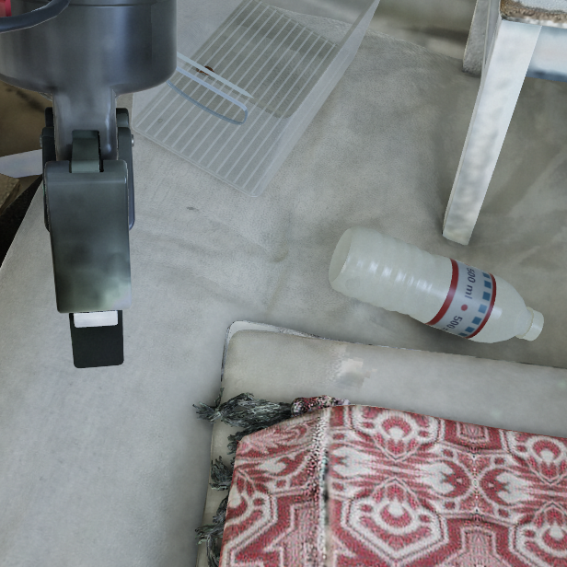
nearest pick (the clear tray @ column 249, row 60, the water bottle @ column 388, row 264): water bottle
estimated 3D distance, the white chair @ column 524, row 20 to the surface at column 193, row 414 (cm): 38.2
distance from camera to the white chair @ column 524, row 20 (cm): 49.0
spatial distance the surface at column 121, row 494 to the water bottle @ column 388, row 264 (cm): 27.9
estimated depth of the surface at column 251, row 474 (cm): 48.1
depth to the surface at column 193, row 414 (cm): 56.3
